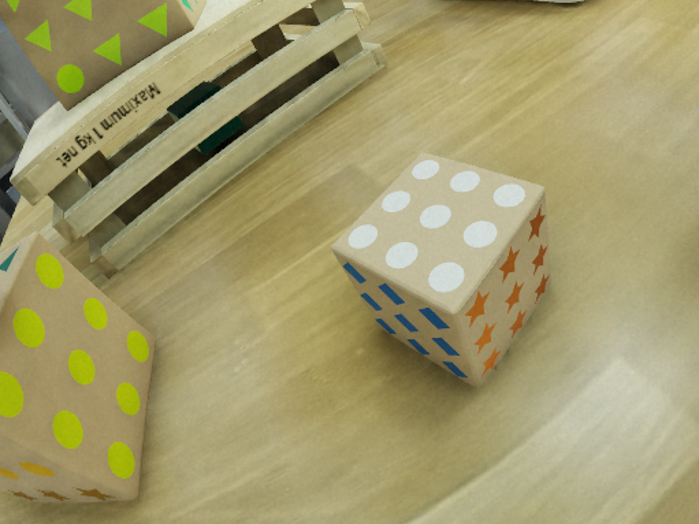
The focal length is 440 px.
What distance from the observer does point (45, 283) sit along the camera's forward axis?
9.2 centimetres

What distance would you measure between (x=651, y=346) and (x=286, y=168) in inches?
5.41

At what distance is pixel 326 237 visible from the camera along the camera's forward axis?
0.133m

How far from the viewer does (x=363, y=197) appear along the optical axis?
0.453ft

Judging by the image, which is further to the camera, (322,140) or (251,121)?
(251,121)

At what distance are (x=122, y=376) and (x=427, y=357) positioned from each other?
81mm

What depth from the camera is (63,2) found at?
12.4 cm

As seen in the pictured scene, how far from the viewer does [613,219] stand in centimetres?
9.6

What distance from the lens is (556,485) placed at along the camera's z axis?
0.067 metres

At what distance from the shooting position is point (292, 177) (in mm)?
162

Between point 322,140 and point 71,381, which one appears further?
point 322,140

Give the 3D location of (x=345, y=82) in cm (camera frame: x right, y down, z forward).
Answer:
(-0.1, -8.0, 18.5)

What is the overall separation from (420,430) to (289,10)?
155 mm

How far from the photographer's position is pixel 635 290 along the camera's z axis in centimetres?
8.3

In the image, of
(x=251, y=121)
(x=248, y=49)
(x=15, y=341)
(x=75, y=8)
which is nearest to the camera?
(x=15, y=341)

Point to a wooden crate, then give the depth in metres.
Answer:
(55,175), 0.134 metres

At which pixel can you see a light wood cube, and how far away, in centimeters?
[88,6], 12.9 centimeters

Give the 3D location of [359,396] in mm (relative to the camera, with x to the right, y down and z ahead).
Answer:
(2, 30, 95)
